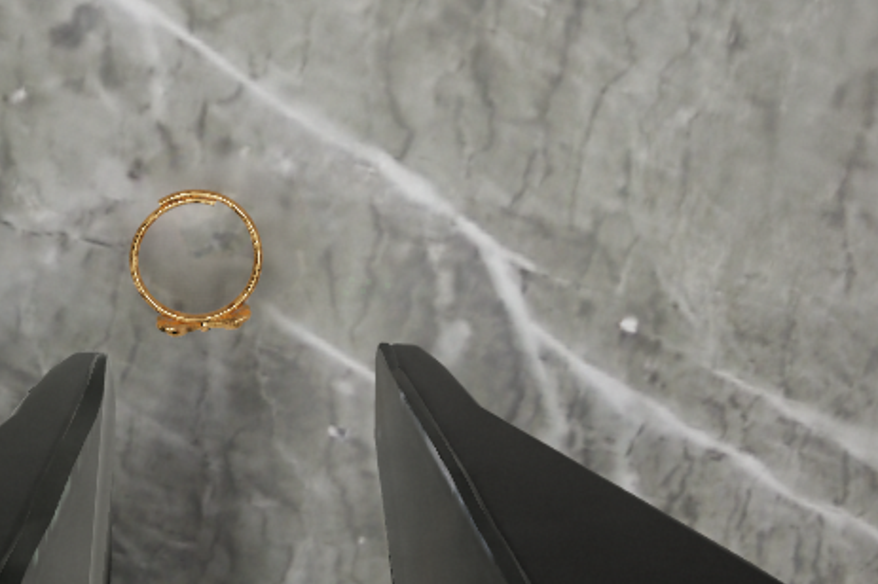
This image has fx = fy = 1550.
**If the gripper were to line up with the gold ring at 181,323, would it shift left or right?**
Left.

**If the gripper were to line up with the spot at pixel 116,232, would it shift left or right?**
Left.

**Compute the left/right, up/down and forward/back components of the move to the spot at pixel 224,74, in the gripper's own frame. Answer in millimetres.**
Left: 3 mm, then up: 41 mm, then forward: 62 mm.

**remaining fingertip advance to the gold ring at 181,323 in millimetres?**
About 60 mm.

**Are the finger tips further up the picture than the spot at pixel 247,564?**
Yes.

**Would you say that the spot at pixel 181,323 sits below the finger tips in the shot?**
No.

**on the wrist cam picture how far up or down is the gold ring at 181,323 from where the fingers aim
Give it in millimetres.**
Up: 2 mm.

